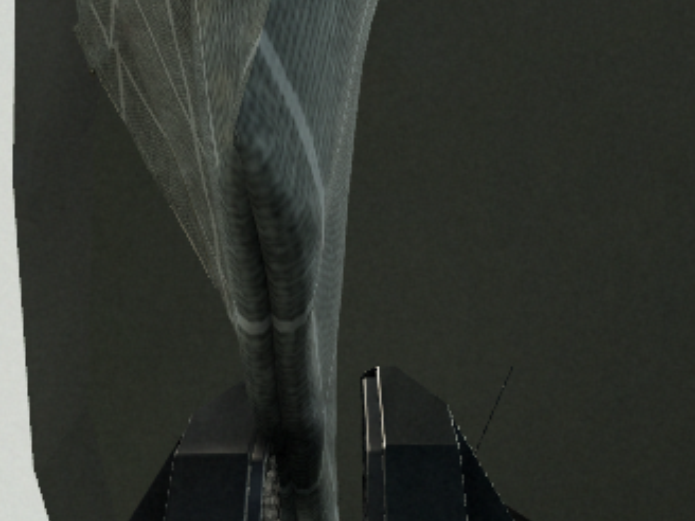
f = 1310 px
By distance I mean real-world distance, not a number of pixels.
point column 312, row 79 / point column 187, row 22 distance - 4 cm.
depth reading for point column 337, row 231 - 13 cm.
lens-to-point column 157, row 45 distance - 15 cm.
